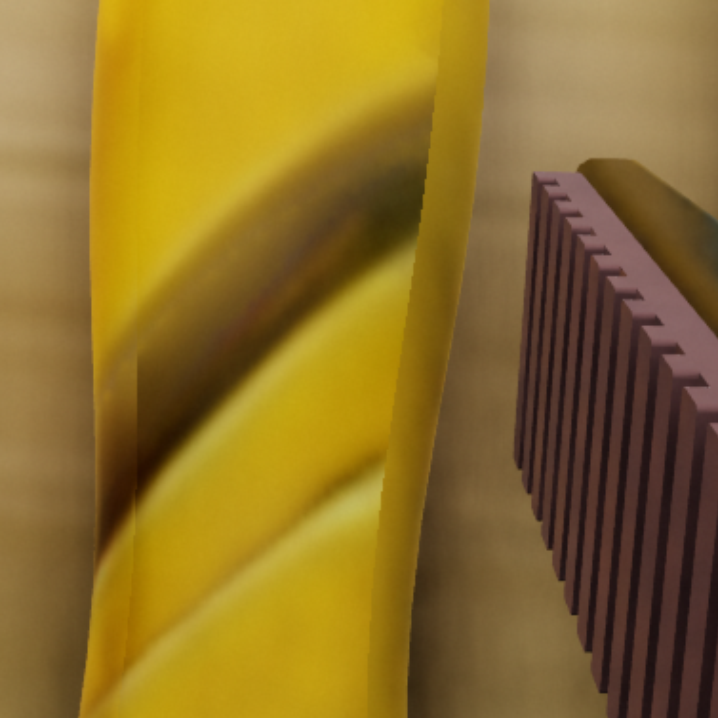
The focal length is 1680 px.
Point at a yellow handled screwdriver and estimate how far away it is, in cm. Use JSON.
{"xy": [305, 362], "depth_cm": 10.2}
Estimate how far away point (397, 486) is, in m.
0.10
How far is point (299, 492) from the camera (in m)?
0.10
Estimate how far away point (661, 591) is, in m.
0.07
